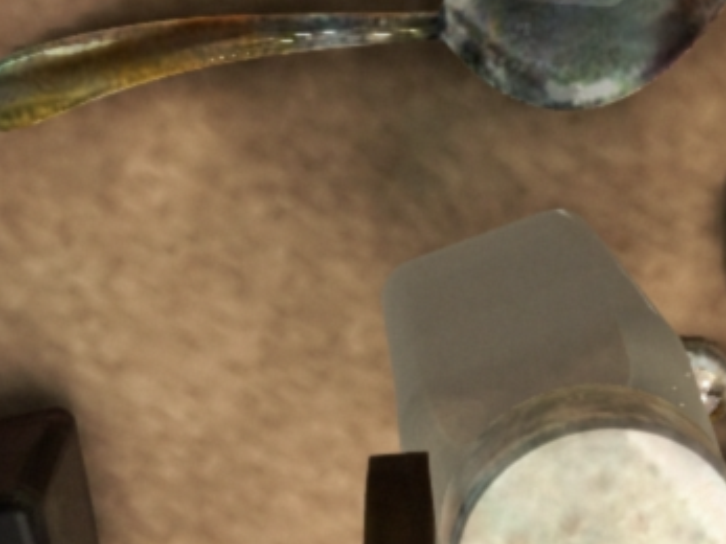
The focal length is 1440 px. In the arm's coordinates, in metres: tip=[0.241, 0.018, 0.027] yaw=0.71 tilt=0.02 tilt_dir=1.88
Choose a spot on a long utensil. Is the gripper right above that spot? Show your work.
Long utensil: pixel (607, 47)
Going straight down, the gripper lands at: (637, 480)
Error right in the picture ≈ 0.012 m (measured in the arm's xy plane; from this camera angle, the point appears left of the landing spot)
Error up in the picture ≈ 0.044 m
Picture right, in the arm's axes = (cos(yaw), sin(yaw)) = (cos(0.71), sin(0.71)) = (0.758, 0.652)
Picture up, in the arm's axes = (-sin(yaw), cos(yaw)) = (-0.652, 0.758)
Move = error right * picture right + error up * picture up = 0.012 * (0.758, 0.652) + 0.044 * (-0.652, 0.758) = (-0.020, 0.041) m
Target = tip + move = (0.241, 0.018) + (-0.020, 0.041) = (0.221, 0.059) m
Distance to move = sqrt((-0.020)^2 + 0.041^2) = 0.046 m
Lined up (within 0.02 m)? 0.046 >= 0.02, so no
